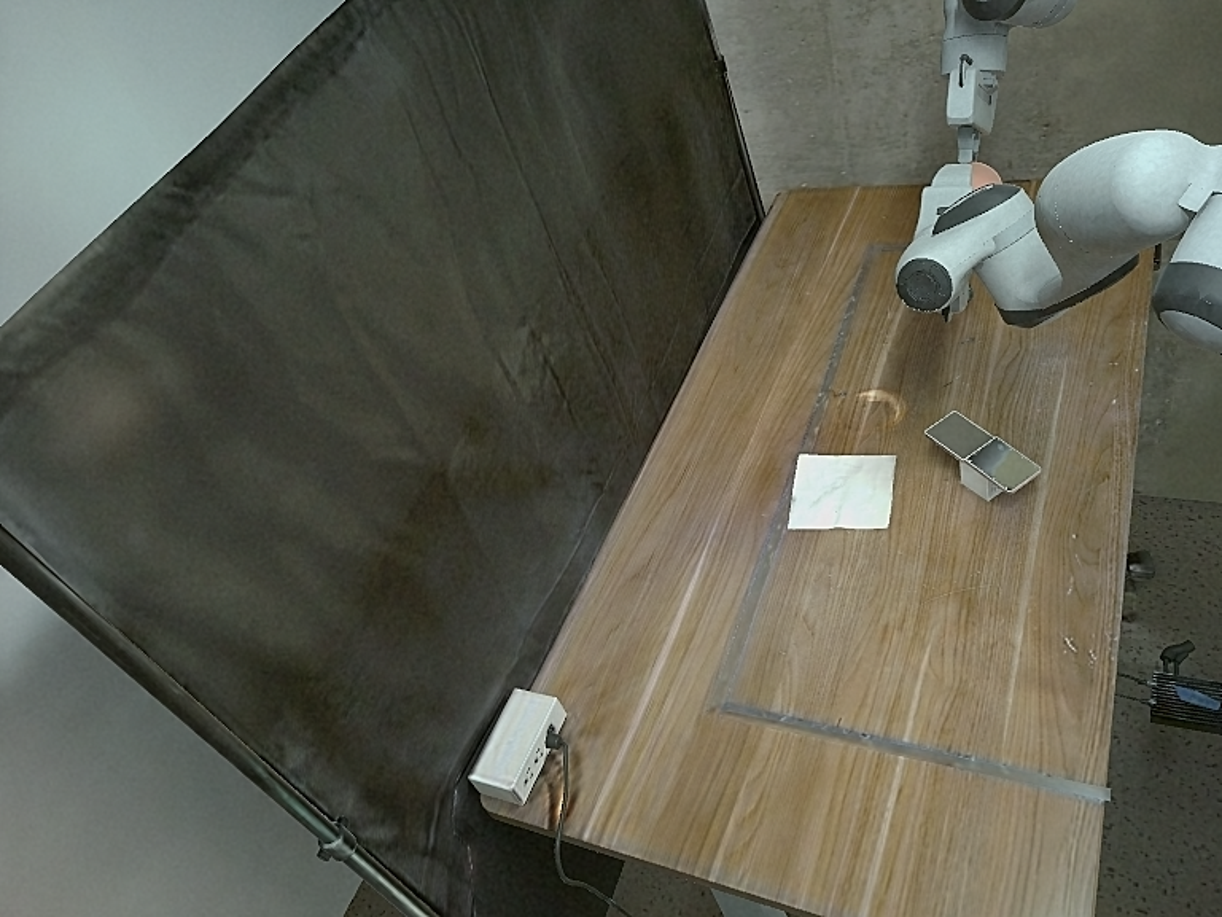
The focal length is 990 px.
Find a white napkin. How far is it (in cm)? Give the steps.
Pixel: (858, 489)
Edges: (792, 491), (892, 492)
Size in the image = sqrt((892 - 792)^2 + (492 - 491)^2) = 100 px
Real size: about 15.0 cm
Depth = focal length * real size / size in the image = 990 * 15.0 / 100 = 148.5 cm
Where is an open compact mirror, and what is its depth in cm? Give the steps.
Pixel: (980, 457)
Edges: (938, 421), (1026, 482)
Size in the image = sqrt((1026 - 938)^2 + (482 - 421)^2) = 107 px
Real size: about 16.1 cm
Depth = focal length * real size / size in the image = 990 * 16.1 / 107 = 149.0 cm
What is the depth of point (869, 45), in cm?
188.2
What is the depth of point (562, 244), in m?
1.400
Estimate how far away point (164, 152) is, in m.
1.636
